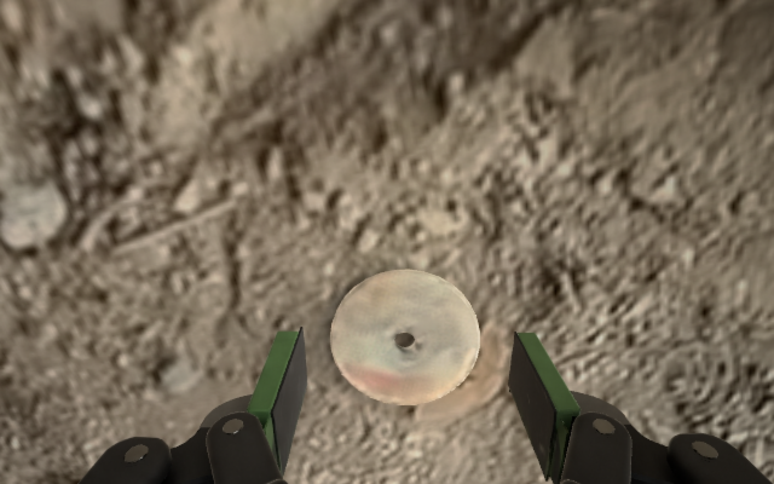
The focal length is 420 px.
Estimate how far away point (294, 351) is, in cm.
12.4
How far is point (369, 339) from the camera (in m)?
0.156
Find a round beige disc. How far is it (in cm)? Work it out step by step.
Pixel: (359, 343)
Opposite edges: (330, 337), (480, 337)
Apparent size = 480 - 330 = 150 px
Actual size ~ 5.6 cm
Depth = focal length * actual size / apparent size = 420 * 5.6 / 150 = 15.7 cm
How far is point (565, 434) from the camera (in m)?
0.099
